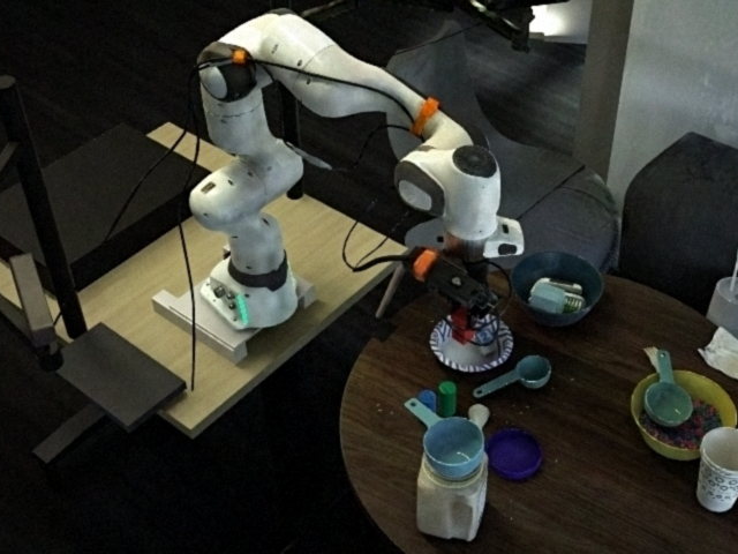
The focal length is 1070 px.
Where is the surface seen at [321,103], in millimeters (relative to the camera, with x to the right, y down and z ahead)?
(-78, -282, 1737)

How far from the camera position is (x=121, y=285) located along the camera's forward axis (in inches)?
98.02

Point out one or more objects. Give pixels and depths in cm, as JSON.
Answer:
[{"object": "teal container", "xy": [464, 448], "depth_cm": 163.3}, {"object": "white patterned cup", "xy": [728, 447], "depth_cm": 169.0}, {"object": "blue purple jar lid", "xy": [524, 458], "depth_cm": 178.3}]

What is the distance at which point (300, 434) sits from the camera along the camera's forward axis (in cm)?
256.7

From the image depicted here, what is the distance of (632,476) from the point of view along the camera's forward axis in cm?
175.5

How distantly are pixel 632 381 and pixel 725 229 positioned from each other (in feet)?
3.39

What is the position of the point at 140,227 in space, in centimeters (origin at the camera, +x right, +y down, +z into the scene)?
(-54.1, -11.6, 253.8)

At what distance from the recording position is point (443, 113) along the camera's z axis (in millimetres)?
1772

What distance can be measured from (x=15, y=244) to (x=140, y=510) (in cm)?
93.5

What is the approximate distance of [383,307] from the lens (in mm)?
3533

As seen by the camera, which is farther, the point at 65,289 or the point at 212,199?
the point at 65,289

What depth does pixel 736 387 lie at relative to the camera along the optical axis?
1.89 metres

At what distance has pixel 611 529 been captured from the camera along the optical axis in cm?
168.1

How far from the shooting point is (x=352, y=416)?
1864 millimetres

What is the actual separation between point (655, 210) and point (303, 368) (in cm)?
110.6

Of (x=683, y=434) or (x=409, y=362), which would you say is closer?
(x=683, y=434)

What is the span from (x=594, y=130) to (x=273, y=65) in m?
2.00

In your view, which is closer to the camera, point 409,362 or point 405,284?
point 409,362
